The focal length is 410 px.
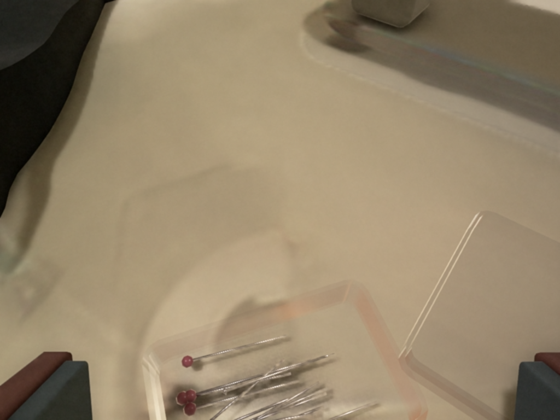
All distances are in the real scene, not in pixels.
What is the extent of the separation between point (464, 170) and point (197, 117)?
3.64 inches

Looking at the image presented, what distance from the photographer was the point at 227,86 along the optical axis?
161 millimetres

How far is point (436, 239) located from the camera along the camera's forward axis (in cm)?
11.5

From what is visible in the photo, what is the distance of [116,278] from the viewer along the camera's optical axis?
0.110 m

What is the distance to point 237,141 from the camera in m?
0.141

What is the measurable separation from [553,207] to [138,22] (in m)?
0.183

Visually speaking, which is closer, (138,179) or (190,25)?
(138,179)

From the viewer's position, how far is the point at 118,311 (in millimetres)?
104

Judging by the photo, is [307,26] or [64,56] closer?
[64,56]

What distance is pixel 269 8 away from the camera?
0.655ft

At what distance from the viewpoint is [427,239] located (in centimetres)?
11.5

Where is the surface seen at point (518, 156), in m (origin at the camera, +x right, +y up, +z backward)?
(0.078, 0.018, -0.135)

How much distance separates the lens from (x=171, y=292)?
10.6cm

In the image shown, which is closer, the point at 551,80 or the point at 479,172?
the point at 479,172

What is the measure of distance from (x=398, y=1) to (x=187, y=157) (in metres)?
0.113

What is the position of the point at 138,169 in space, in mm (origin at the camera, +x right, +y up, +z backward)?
(-46, 13, -134)

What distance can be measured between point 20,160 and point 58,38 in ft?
0.168
